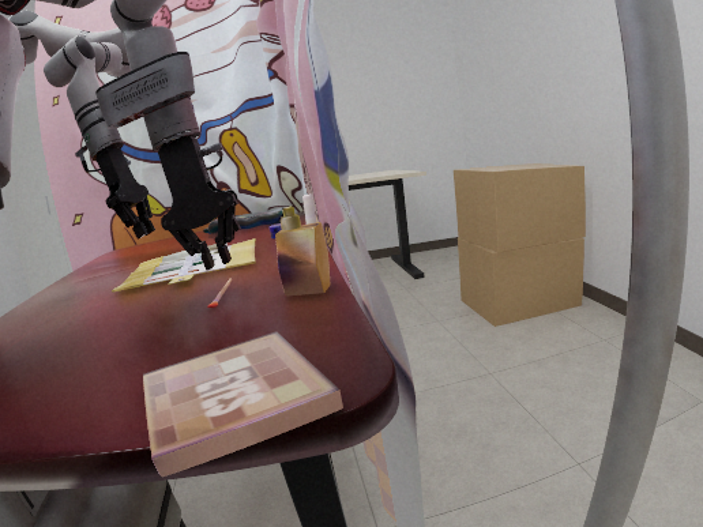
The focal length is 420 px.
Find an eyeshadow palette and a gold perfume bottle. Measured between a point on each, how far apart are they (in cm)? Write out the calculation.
Eyeshadow palette: pixel (220, 414), depth ≈ 20.2 cm
Gold perfume bottle: pixel (303, 258), depth ≈ 40.5 cm
Gap in the image plane ≈ 10.0 cm
Depth gap = 40.5 - 20.2 = 20.3 cm
Total distance = √(gap in the image plane² + depth gap²) = √(10.0² + 20.3²) = 22.6 cm
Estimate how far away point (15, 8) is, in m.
0.39
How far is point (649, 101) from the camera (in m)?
0.11
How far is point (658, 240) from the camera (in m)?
0.12
